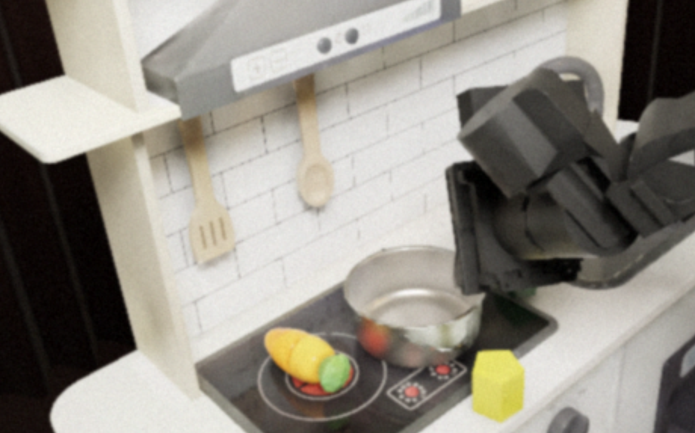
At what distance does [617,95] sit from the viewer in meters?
0.954

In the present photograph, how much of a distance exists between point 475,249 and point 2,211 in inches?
40.83

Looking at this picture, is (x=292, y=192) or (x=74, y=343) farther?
(x=74, y=343)

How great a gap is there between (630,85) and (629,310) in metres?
1.643

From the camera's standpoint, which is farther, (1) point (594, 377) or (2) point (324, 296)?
(2) point (324, 296)

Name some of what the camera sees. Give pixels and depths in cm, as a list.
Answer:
- wooden spoon [318,193]: 75.9 cm
- yellow block [502,396]: 61.5 cm
- wooden slotted spatula [219,234]: 69.7 cm
- silver pot [404,287]: 76.5 cm
- knob [573,427]: 69.6 cm

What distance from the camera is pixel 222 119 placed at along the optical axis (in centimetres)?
68.7

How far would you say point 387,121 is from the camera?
0.819 meters

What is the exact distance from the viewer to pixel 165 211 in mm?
680

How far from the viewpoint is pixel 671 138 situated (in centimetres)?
45.5

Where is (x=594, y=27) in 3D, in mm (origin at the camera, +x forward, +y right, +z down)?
(934, 284, -217)

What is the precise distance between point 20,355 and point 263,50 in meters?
1.098

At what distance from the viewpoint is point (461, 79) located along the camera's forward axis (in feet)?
2.858

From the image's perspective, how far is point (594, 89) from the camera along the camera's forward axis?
0.926m

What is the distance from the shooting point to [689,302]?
2.653 ft

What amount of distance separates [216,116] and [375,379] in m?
0.256

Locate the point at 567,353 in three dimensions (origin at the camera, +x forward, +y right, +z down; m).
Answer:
(0.691, 0.185, 0.116)
